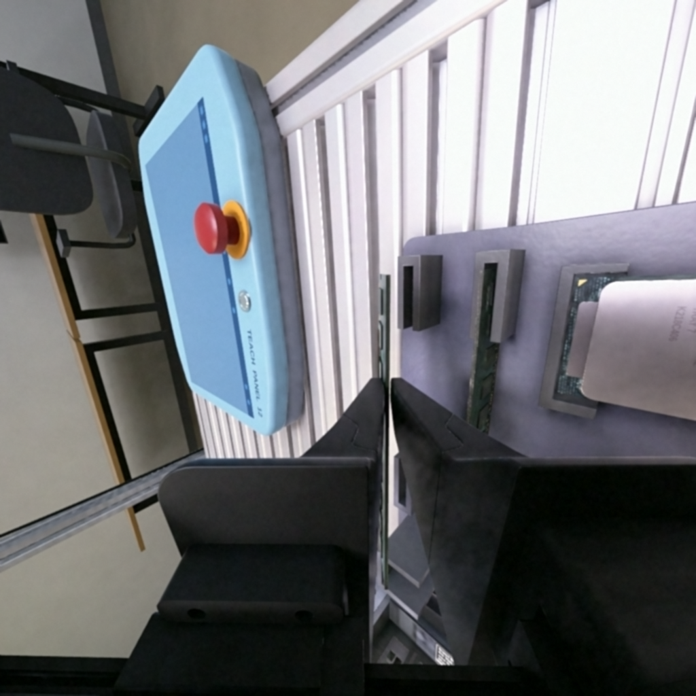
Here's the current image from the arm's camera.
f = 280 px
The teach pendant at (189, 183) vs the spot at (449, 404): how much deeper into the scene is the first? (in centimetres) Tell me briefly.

Depth difference is 8.4cm.

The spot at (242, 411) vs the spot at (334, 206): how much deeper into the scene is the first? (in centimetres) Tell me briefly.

Depth difference is 8.6cm.

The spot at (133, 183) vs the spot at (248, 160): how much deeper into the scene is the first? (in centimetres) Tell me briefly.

Depth difference is 120.2cm.

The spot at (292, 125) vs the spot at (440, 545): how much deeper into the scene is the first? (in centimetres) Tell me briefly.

Depth difference is 13.5cm.

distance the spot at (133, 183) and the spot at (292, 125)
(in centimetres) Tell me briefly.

Approximately 169.7cm.

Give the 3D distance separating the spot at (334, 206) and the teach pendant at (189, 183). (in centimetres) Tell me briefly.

Around 14.4cm.

